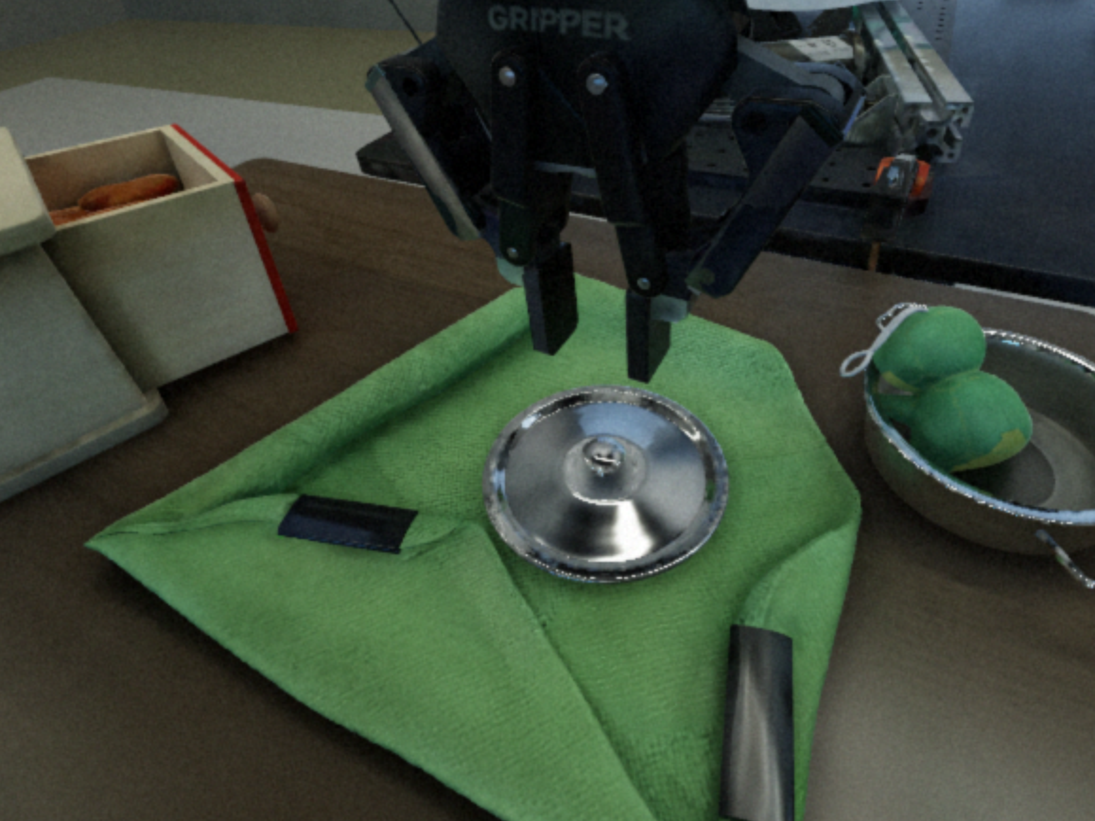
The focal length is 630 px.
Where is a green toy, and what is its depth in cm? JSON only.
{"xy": [955, 428], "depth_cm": 22.5}
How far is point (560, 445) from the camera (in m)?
0.262
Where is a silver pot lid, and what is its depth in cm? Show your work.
Pixel: (568, 466)
Edges: (482, 484), (730, 484)
Span in the image = 730 - 482 = 248 px
Physical span ≈ 9.7 cm
Depth = focal length × physical span / span in the image = 630 × 9.7 / 248 = 24.6 cm
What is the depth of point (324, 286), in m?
0.386
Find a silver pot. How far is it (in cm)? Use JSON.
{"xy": [1065, 500], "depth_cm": 23.2}
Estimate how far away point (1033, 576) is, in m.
0.212
